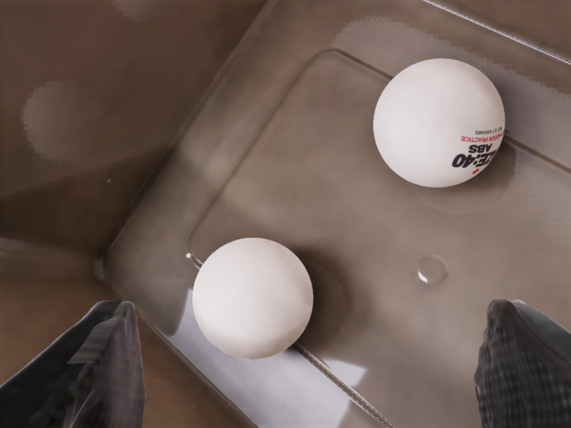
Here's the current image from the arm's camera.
Tell me the distance from the viewpoint to the spot at pixel (293, 224).
1. 11 cm
2. 5 cm
3. 49 cm
4. 23 cm
4
Quick one: depth of the white table tennis ball at pixel (229, 291)?
1. 12 cm
2. 19 cm
2
Where along the depth axis is the spot at pixel (330, 403), counting from the camera?
1. 21 cm
2. 10 cm
3. 44 cm
1
At what distance from the camera does the spot at pixel (570, 137) appear?
1. 41 cm
2. 20 cm
2
Checking: how far is the spot at pixel (468, 127) from my camera right now?
1. 10 cm
2. 18 cm
2
